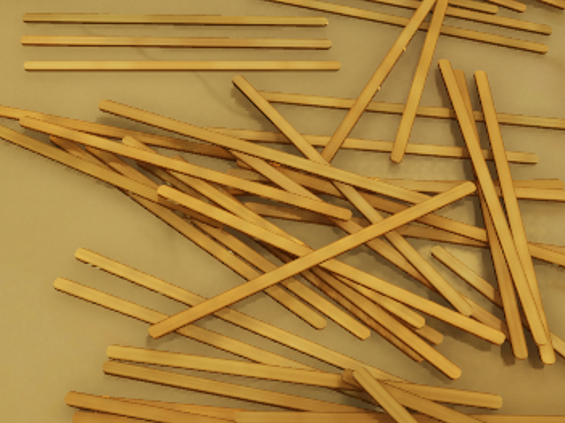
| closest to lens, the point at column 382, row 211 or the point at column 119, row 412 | The point at column 119, row 412 |
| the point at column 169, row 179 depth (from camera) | 360 mm |
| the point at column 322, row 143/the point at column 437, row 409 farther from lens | The point at column 322, row 143 |
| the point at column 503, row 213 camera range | 357 mm |
